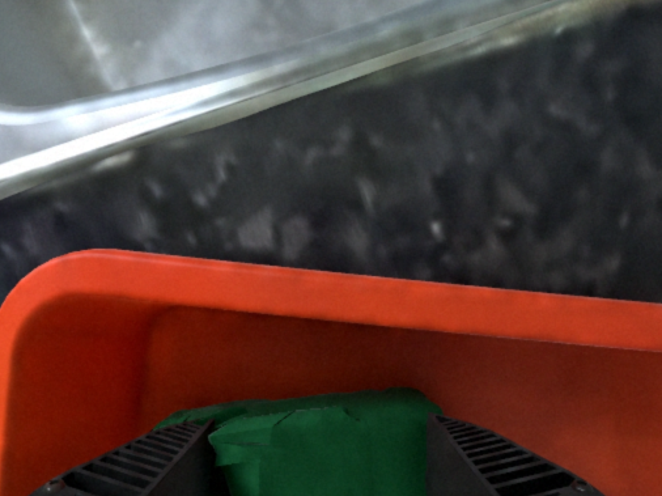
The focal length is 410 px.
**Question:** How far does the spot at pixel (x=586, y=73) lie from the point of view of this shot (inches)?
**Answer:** It's about 6.7 in away.

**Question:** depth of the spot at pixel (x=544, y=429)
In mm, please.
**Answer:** About 163 mm.

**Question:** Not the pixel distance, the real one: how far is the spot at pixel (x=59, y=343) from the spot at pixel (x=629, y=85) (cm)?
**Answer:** roughly 22.8 cm

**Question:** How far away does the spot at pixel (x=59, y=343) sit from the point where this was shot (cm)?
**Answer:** Looks like 11.9 cm.

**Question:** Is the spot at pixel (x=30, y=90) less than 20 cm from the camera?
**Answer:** no

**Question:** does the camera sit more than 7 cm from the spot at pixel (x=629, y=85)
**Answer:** yes

